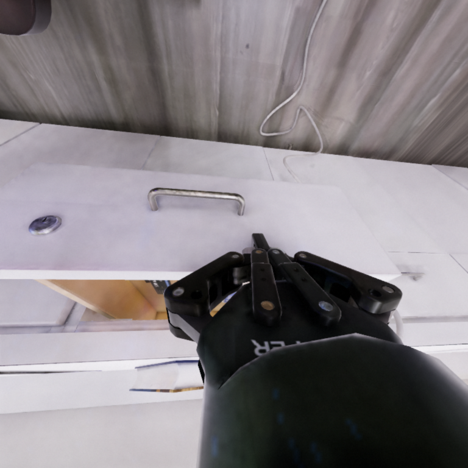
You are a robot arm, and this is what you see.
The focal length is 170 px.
[request] Straight-line distance, gripper fingertips to the surface at (116,320) in inches?
[reply] 12.0 inches
[request] Let me know the depth of the surface at (14,343). Answer in inches.
[reply] 9.7 inches
[request] How far is the book at pixel (189,370) displaced sideways from the gripper fingers in inches?
[reply] 4.0 inches left
[request] How far must the jaws travel forward to reach the level of the book at pixel (189,370) in inches?
[reply] 1.1 inches
